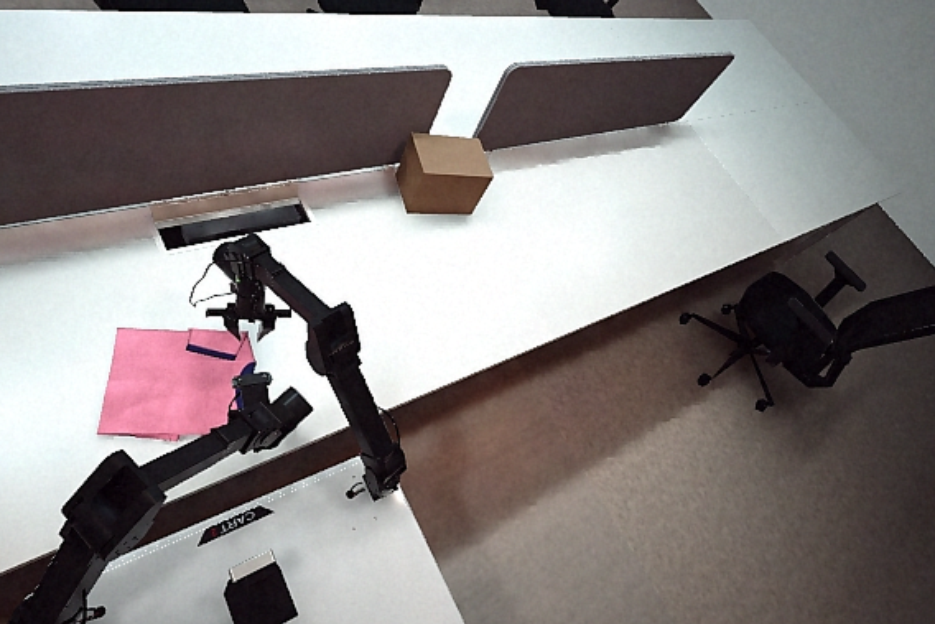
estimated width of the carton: 29 centimetres
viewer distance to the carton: 142 centimetres
